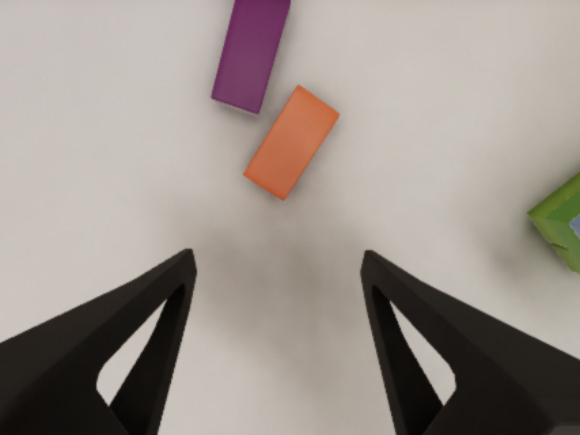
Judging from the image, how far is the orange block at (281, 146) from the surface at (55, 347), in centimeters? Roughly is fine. 13 centimeters
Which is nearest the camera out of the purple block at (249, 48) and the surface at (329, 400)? the purple block at (249, 48)
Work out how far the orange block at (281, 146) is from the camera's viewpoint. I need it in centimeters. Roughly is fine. 15 centimeters
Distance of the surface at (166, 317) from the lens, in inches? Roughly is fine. 4 inches
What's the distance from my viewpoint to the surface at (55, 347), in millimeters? 50 millimeters
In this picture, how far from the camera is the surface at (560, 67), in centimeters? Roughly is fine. 16 centimeters
